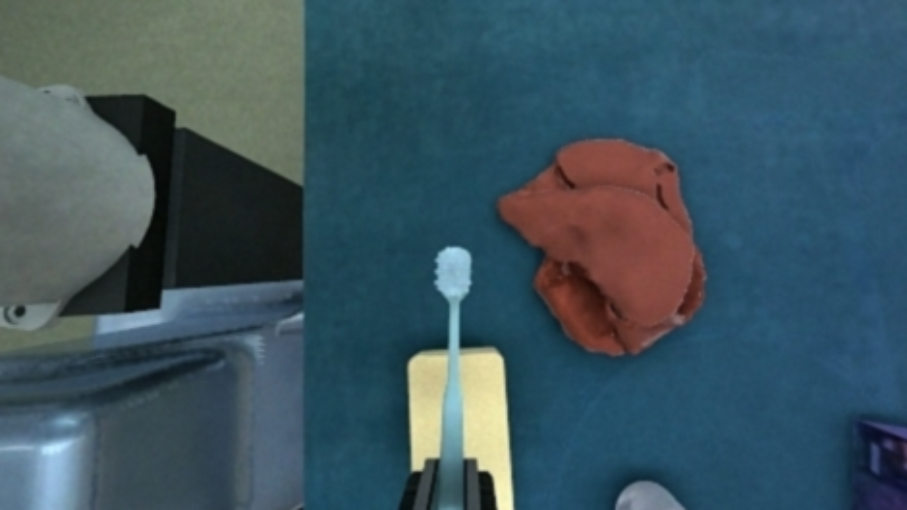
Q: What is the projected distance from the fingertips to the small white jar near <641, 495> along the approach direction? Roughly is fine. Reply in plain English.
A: Around 0.09 m forward.
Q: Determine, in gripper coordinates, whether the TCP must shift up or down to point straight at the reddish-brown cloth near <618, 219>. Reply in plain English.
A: To aim directly at the reddish-brown cloth near <618, 219>, the end effector must shift, in its own frame, up.
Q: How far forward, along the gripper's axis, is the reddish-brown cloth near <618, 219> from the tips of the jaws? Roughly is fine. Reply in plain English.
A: Approximately 0.08 m.
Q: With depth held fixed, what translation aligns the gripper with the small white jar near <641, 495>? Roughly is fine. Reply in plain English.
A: Approximately 0.13 m to the right and 0.06 m down.
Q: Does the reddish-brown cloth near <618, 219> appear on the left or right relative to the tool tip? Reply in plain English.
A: Right, no doubt.
